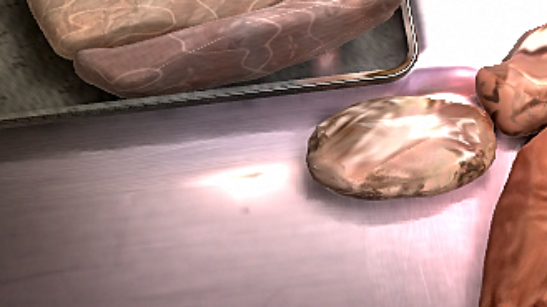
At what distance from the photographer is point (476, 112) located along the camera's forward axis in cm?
165.7

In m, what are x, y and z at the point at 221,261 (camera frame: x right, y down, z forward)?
(-0.051, 0.108, 1.629)

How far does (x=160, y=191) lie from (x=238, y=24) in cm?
18.9

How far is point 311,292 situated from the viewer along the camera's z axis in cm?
162.0

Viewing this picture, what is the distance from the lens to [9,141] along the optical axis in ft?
5.475

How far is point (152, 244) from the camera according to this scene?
1.633 m

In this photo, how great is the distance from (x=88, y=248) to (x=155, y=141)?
0.131m

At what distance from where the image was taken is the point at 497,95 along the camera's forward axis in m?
1.658

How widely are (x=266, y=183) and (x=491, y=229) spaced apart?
231mm

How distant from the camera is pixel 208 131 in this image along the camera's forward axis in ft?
5.509

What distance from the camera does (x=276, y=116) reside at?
1688 mm

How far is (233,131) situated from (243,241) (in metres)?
0.119

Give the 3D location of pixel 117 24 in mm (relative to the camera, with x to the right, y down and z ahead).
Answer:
(-157, -130, 1636)

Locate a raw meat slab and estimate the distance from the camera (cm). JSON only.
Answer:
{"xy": [231, 37], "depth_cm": 162.0}

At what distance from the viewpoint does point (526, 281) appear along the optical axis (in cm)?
156.2
